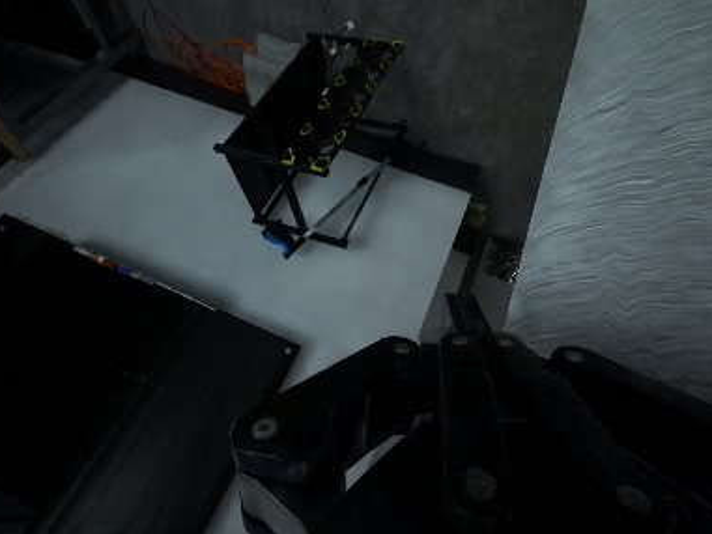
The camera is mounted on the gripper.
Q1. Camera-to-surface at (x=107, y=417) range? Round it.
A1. approximately 1.1 metres

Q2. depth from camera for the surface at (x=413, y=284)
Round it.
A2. approximately 1.4 metres

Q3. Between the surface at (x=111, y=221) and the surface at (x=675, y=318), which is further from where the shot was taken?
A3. the surface at (x=111, y=221)

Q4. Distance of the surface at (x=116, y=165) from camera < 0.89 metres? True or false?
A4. false

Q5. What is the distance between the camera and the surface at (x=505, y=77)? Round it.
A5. approximately 1.4 metres

